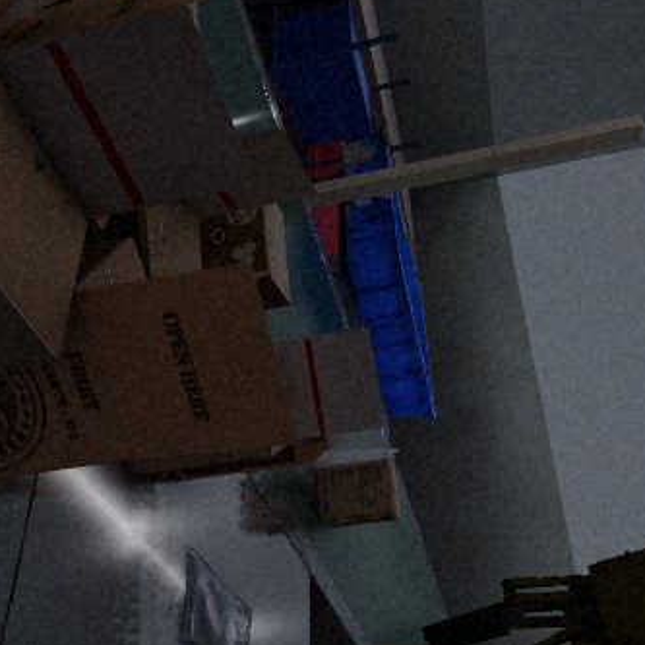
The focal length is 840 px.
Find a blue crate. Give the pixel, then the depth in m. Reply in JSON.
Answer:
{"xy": [378, 303], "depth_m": 1.912}

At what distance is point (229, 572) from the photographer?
0.737 m

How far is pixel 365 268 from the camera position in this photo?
1.831 meters

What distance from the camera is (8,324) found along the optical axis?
271mm

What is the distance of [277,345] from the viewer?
614mm

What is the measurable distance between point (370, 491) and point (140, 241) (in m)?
0.806

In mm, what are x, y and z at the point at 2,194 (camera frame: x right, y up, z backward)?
(-102, 40, -270)

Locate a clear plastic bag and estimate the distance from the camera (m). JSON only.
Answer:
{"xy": [215, 622], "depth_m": 0.660}

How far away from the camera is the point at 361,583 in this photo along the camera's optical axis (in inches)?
54.67

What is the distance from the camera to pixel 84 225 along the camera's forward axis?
325 mm

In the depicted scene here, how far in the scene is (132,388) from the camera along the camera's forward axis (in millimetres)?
320

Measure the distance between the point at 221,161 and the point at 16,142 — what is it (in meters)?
0.070

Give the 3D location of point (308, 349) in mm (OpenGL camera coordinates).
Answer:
(-11, -21, -609)

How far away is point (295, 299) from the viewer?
1240 mm
